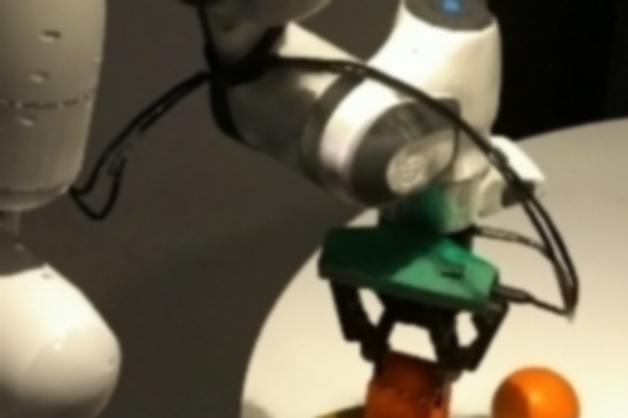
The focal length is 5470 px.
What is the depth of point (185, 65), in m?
5.300
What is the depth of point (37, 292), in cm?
375.9
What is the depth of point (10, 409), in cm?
374.7
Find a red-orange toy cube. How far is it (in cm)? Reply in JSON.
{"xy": [392, 416], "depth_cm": 427.4}
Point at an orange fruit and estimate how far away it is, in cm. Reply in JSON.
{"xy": [536, 416], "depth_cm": 443.0}
